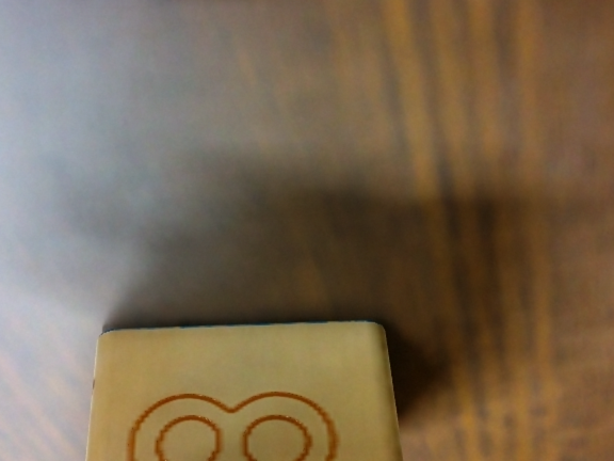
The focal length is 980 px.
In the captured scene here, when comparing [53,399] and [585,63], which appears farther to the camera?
[53,399]

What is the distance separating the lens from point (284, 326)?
0.10m

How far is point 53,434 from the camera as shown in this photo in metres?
0.12

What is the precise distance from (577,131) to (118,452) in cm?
5.0

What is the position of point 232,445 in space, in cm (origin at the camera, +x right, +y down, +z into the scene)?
(-0.7, 2.0, 9.1)

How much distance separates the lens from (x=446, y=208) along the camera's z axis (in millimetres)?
90

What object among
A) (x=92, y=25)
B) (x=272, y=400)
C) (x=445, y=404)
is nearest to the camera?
(x=92, y=25)

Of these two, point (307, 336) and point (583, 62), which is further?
point (307, 336)

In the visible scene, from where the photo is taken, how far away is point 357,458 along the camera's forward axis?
90 millimetres

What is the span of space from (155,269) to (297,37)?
3.0 cm

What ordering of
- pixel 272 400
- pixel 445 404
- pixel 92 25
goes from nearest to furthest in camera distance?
1. pixel 92 25
2. pixel 272 400
3. pixel 445 404

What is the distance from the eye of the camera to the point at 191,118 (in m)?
0.08

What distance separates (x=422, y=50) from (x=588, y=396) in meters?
0.06

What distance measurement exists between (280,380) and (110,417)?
0.02 m

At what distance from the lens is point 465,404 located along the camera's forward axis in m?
0.12

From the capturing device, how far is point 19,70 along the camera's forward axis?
0.07 meters

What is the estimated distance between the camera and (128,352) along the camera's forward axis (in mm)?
97

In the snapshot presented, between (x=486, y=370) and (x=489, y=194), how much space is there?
1.13 inches

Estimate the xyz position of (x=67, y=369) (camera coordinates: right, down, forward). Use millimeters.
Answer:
(-26, 15, 106)

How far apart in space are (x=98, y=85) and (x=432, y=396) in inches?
2.24

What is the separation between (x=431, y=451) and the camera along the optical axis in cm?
12.3

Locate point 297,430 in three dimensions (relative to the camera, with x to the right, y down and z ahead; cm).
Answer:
(-0.1, 1.9, 9.2)
